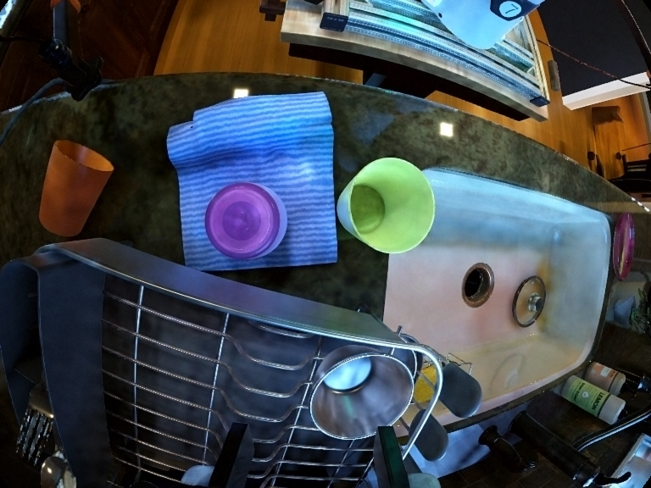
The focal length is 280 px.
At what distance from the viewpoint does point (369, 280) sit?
301 mm

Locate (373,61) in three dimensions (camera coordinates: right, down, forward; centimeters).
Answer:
(8.7, -33.1, 41.9)

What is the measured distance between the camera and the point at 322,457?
0.30 meters

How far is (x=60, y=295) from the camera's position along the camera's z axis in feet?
0.40

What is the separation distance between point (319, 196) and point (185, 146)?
14.2cm

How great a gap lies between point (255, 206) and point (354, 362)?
0.17 meters

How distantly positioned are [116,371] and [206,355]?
13.1 centimetres

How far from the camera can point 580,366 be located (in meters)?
0.47

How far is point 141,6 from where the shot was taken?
2.057ft

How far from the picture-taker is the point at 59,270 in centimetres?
12.0

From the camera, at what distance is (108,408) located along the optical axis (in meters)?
0.24

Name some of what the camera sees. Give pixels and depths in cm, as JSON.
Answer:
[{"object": "light green plastic cup", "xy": [397, 191], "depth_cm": 26.1}, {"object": "orange plastic cup", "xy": [63, 212], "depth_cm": 18.0}, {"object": "glass pot lid", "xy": [529, 302], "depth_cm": 60.9}, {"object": "metal container", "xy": [349, 395], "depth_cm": 24.6}, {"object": "small potted plant", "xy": [624, 310], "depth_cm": 42.7}]

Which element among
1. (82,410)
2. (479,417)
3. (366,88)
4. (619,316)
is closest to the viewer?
(82,410)

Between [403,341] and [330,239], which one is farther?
[330,239]

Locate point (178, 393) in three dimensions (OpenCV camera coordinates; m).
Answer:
(-0.173, 0.176, 0.260)

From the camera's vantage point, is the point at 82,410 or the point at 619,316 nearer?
the point at 82,410

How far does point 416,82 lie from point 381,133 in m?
0.30

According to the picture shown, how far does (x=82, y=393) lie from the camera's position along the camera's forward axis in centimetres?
15.2
